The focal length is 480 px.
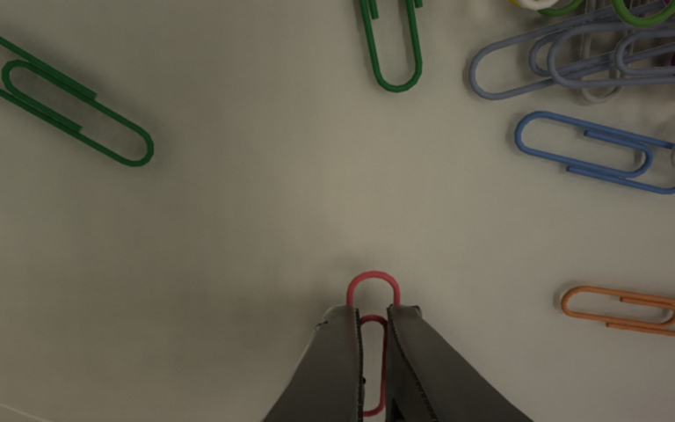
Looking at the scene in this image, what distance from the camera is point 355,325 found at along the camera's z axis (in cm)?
6.8

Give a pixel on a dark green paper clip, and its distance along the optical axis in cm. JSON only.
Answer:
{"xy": [59, 122], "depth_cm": 7.2}

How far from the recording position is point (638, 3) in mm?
65

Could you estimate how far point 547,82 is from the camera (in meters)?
0.068

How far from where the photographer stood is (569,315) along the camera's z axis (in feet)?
0.292

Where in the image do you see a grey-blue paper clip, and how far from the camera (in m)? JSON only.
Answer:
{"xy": [528, 87], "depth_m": 0.069}

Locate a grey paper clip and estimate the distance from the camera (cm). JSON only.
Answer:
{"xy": [590, 98], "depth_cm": 7.0}

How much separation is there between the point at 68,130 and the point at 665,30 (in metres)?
0.083

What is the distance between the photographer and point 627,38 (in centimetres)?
6.2

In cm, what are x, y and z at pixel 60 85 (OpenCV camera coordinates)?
(-4.0, -1.8, 6.9)

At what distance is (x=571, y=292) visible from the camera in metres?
0.087

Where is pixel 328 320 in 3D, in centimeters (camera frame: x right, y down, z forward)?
(-0.1, 1.6, 6.9)

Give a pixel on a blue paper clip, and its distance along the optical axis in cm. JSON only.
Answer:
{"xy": [578, 171], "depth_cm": 7.6}

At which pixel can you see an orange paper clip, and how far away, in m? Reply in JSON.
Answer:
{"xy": [642, 297], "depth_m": 0.087}

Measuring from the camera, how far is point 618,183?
7.7 cm

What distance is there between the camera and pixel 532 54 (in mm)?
67

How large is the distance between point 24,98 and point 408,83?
0.182ft

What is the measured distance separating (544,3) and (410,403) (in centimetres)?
4.8

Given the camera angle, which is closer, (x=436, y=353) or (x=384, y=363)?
(x=436, y=353)

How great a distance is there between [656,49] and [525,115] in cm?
1.8
